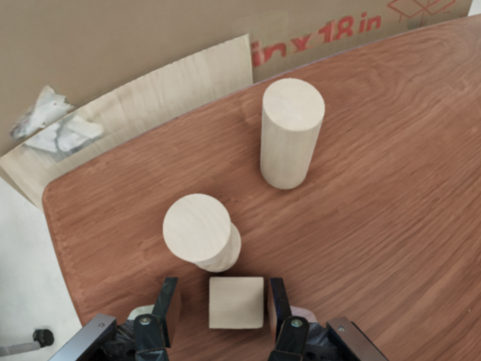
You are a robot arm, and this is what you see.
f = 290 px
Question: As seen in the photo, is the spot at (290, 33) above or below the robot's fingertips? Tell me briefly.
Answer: The spot at (290, 33) appears above the robot's fingertips in the photo.

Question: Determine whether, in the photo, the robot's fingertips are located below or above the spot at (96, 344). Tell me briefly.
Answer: In the photo, the robot's fingertips are above the spot at (96, 344).

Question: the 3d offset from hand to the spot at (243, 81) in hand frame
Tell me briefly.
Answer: Should be 13 millimetres to the right, 123 millimetres up and 99 millimetres forward.

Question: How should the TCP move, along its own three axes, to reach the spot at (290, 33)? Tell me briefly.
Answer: 51 millimetres to the right, 164 millimetres up and 93 millimetres forward, gripper frame.

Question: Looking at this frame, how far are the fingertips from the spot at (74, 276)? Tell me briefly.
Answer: I'd put it at 101 millimetres.

